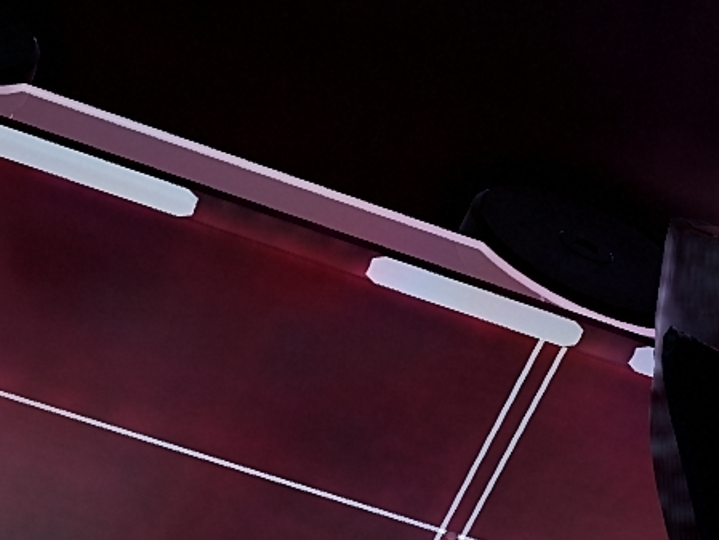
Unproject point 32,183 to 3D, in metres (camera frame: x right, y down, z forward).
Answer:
(-0.040, -0.011, 0.166)

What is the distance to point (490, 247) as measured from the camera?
191 mm

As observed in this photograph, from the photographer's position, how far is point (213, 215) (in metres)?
0.168

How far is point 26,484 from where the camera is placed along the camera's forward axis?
188mm

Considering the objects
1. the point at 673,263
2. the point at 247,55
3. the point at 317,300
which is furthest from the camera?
the point at 247,55

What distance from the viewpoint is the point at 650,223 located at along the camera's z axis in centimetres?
22.0

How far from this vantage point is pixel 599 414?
0.600ft

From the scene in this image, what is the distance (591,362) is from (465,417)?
18 millimetres

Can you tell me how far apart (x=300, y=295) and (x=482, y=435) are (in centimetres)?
3.2

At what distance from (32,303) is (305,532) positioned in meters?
0.051

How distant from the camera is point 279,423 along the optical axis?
18.3 cm

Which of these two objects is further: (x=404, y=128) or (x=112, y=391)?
(x=404, y=128)

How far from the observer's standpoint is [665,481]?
4.79 inches

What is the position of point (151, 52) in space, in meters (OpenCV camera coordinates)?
(-0.031, -0.033, 0.205)

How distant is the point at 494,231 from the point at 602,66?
0.034m

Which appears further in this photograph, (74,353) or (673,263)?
(74,353)

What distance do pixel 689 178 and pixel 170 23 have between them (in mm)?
84

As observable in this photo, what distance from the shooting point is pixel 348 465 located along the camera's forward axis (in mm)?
187

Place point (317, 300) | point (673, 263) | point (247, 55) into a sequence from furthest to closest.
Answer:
point (247, 55) → point (317, 300) → point (673, 263)

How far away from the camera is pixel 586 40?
20.5cm

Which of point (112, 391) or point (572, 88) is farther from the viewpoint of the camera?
point (572, 88)

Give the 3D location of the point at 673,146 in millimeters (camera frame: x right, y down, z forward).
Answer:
(49, -19, 213)
